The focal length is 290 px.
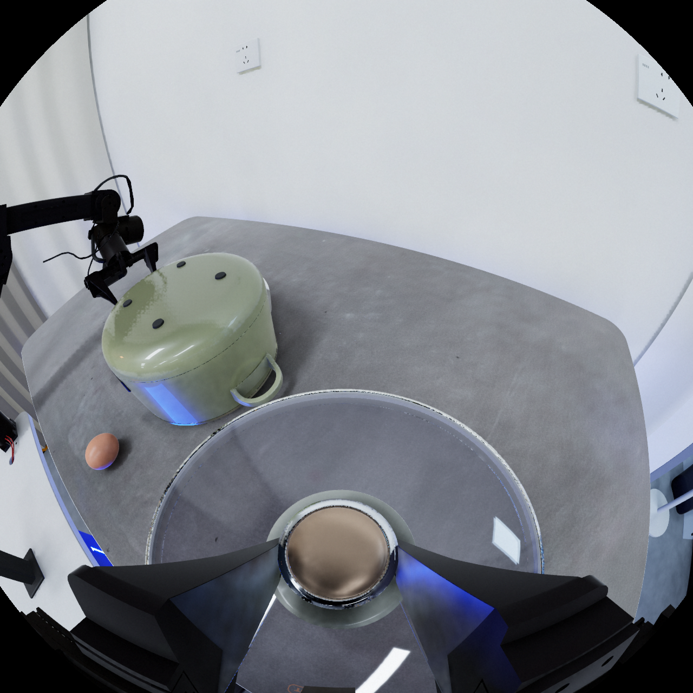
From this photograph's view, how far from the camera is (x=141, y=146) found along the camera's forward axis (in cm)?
78.8

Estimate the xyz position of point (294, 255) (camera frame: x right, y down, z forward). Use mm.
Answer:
(-118, -208, 634)

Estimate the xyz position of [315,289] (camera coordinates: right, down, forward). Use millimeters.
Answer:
(-57, -107, 535)

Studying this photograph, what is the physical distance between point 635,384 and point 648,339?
21.8cm

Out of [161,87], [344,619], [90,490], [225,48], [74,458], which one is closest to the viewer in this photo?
[344,619]

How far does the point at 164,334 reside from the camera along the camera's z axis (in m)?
0.265

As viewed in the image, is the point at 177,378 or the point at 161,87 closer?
the point at 177,378

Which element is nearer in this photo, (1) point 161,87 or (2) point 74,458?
(2) point 74,458

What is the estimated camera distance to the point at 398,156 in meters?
0.502

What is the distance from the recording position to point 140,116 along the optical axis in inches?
26.60

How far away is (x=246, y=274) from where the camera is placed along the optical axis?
343 millimetres

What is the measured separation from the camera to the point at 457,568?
5.9 centimetres

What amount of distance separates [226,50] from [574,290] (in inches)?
41.00

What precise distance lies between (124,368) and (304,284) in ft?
1.200

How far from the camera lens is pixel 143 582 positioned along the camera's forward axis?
36 millimetres

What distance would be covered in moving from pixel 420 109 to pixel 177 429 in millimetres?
676

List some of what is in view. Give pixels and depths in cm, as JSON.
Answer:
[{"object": "brown egg", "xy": [95, 457], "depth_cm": 25.7}, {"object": "green pot", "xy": [177, 315], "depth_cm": 28.5}]

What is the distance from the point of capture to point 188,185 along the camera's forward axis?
83.4 centimetres
